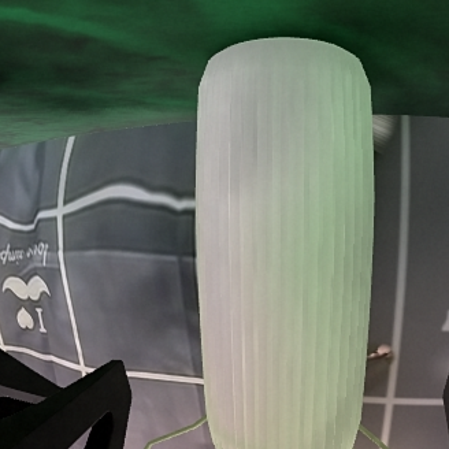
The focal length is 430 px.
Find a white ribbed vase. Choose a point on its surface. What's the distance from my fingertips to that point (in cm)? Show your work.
Where the fingertips would meet: at (287, 381), depth ≈ 11.5 cm
White ribbed vase: at (286, 129), depth ≈ 14.0 cm
Ahead = object depth − fingertip depth = 14.0 − 11.5 = 2.5 cm
Right of the fingertips ≈ 0.1 cm
Down from the fingertips ≈ -7.9 cm
Total distance = √(ahead² + right² + down²) = √(2.5² + 0.1² + (-7.9)²) = 8.3 cm
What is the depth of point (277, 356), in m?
0.159
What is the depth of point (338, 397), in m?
0.171
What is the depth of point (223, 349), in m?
0.167
